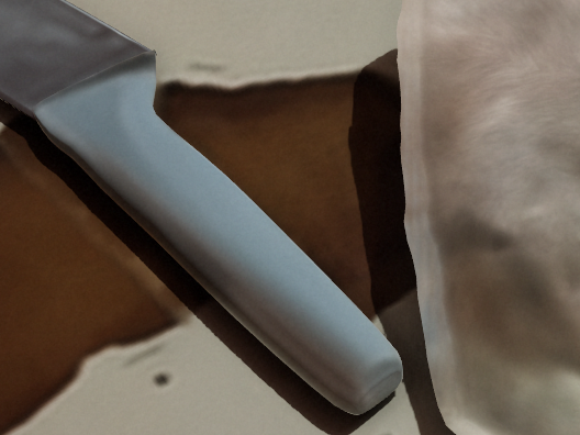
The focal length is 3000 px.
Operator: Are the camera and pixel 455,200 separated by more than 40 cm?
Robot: Yes.
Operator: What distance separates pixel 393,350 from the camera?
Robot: 70.9 cm.
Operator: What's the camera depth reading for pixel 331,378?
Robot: 70.4 cm.
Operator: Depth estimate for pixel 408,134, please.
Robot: 72.2 cm.
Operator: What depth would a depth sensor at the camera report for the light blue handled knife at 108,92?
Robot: 76.2 cm.
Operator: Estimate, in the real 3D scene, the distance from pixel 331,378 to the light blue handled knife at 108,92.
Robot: 10.6 cm.
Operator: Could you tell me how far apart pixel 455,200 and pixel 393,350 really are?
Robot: 4.0 cm.
